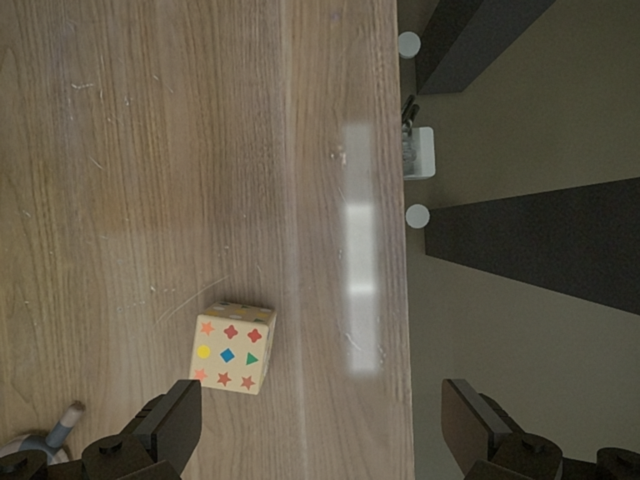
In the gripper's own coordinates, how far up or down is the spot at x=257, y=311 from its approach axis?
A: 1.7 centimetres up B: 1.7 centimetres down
B
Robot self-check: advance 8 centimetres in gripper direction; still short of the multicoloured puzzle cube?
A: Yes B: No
A
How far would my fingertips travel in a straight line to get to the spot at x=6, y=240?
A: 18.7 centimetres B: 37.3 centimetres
B
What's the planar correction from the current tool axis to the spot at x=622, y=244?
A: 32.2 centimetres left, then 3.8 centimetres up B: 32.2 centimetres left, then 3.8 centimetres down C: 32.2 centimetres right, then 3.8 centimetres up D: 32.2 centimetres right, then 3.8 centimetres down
C
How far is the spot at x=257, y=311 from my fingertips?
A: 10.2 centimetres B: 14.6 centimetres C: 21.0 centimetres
C
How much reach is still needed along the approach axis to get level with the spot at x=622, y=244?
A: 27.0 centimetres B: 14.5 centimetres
A
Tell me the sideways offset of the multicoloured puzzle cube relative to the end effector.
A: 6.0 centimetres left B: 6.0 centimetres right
A
